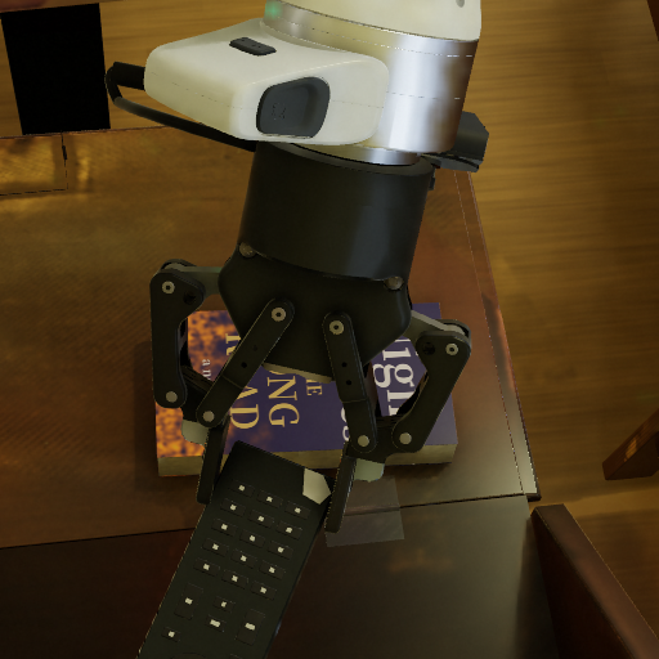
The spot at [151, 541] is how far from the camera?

around 3.2 feet

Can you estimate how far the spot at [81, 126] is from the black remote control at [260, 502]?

around 3.1 feet

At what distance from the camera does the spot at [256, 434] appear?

around 3.2 feet

